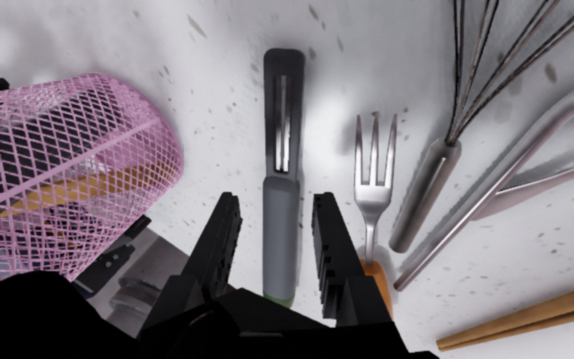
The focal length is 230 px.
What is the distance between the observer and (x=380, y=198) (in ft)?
0.360

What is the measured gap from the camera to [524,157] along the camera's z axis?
79mm

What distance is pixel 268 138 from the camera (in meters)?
0.104

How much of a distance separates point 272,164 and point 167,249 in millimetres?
426

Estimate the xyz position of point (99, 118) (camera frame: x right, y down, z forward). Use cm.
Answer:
(-9.7, -3.1, 11.7)

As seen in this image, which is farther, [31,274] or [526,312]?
[526,312]

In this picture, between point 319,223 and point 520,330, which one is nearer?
point 319,223

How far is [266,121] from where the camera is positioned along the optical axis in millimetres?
99

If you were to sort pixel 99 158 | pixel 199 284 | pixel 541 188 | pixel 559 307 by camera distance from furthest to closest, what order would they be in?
pixel 99 158 → pixel 559 307 → pixel 541 188 → pixel 199 284

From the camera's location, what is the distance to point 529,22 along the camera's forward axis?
0.060 meters

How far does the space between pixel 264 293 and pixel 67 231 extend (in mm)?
126

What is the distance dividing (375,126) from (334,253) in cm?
5.7

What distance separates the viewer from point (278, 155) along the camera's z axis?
0.359ft

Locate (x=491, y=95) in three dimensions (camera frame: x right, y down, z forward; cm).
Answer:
(6.0, -2.4, 6.6)

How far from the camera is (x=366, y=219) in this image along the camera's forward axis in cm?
11.4

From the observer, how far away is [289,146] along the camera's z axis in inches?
4.08
